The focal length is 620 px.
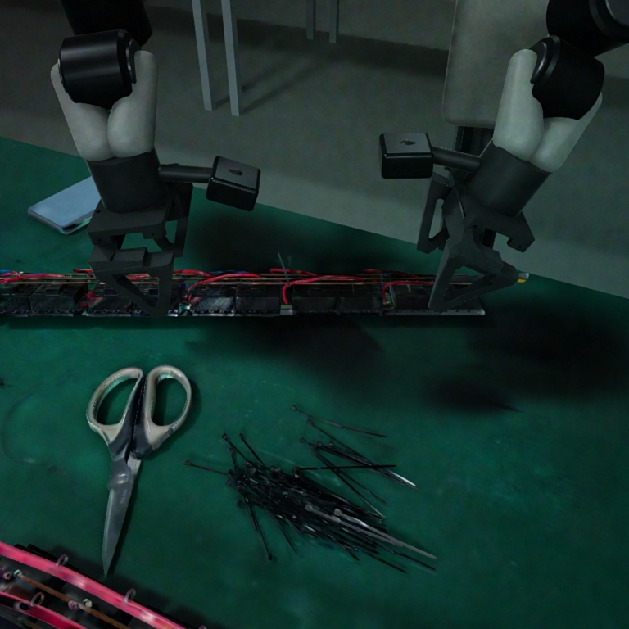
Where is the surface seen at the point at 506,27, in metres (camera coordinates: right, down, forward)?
(0.252, -0.376, 0.819)

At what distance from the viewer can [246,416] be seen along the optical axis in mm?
531

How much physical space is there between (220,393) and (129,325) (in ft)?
0.436

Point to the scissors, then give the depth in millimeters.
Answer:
(117, 507), 460 millimeters

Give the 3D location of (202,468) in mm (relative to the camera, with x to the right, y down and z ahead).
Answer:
(-88, 121, 490)

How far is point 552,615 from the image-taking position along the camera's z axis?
1.338ft

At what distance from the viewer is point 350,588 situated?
421 millimetres

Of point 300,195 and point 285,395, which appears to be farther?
point 300,195

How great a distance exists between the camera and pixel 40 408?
53.7 cm

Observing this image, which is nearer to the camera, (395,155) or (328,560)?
(328,560)

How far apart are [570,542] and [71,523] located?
14.18 inches

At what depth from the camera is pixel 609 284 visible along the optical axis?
1.878 m

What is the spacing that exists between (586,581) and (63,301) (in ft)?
1.647

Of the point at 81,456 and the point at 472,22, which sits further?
the point at 472,22

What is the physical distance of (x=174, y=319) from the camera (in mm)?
622

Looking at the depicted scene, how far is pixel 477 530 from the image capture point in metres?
0.453

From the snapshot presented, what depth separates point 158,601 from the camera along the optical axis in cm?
41.4

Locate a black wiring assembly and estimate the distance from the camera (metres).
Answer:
(260, 299), 0.603 metres

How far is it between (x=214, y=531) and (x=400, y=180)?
203.9cm
